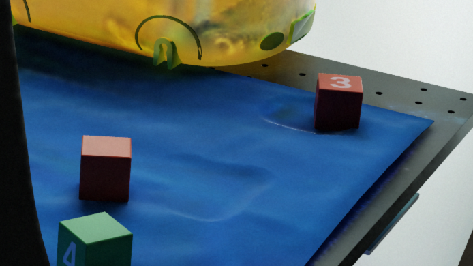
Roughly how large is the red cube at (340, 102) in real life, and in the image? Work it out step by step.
Actual size ≈ 3.3 cm
Opposite edges: (314, 100), (361, 105)
Apparent size = sqrt((361 - 314)^2 + (105 - 100)^2) = 47 px
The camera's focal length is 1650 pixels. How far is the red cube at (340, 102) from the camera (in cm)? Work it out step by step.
Distance = focal length * actual size / apparent size = 1650 * 3.3 / 47 = 115.9 cm
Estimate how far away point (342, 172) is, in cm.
103.3
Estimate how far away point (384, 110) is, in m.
1.15
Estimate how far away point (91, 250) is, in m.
0.87
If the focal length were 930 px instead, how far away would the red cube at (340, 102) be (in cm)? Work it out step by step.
Distance = focal length * actual size / apparent size = 930 * 3.3 / 47 = 65.3 cm
